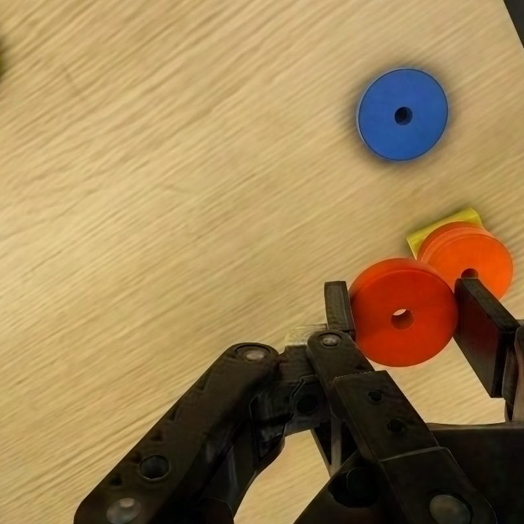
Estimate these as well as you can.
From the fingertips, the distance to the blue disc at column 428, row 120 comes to 8.4 cm.
